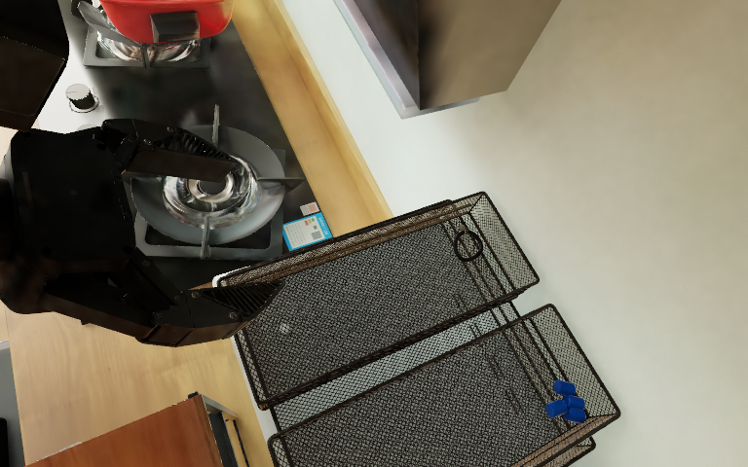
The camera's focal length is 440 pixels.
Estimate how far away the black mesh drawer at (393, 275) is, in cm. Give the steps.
Real size ≈ 30.4 cm
Edge pixels: (236, 346), (507, 225)
Apparent size = √((507 - 236)² + (346 - 225)²) = 297 px
Depth = focal length × real size / apparent size = 440 × 30.4 / 297 = 45.0 cm
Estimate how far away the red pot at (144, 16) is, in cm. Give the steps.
Real size ≈ 6.3 cm
Edge pixels: (163, 3), (163, 42)
Apparent size = 42 - 3 = 39 px
Depth = focal length × real size / apparent size = 440 × 6.3 / 39 = 71.1 cm
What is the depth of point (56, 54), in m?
0.139
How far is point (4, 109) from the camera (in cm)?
14.5
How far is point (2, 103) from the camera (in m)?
0.143
